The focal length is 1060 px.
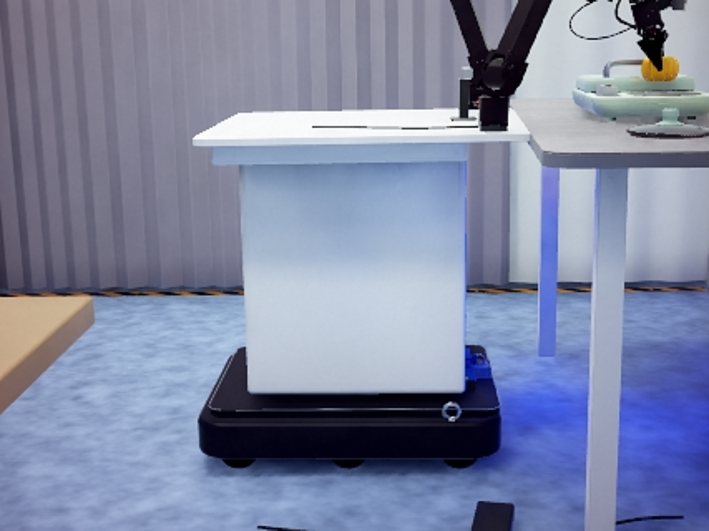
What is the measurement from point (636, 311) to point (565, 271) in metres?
0.368

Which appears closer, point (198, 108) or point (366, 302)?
point (366, 302)

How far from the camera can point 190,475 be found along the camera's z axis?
2372mm

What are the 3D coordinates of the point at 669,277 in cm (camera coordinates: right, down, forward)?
(116.3, 4.6, 391.5)

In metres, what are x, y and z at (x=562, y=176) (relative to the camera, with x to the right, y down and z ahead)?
(0.756, -0.324, 3.863)

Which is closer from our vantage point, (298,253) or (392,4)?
(298,253)

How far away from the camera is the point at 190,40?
377.3 centimetres

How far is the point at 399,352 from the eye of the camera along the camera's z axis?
2374 mm

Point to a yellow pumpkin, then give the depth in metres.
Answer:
[664,75], 2.319 metres

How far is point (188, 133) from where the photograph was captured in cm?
383.3

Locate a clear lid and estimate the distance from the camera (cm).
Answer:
[669,120], 200.7 cm

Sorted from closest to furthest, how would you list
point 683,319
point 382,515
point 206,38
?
point 382,515 → point 683,319 → point 206,38

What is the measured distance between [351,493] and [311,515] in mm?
129

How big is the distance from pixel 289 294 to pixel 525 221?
1736 millimetres

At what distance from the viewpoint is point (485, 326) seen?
3.510m

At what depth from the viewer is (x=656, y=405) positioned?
2.752 metres

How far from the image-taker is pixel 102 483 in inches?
91.97

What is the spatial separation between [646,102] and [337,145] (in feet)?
2.219

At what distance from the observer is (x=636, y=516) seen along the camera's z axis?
2.136 metres
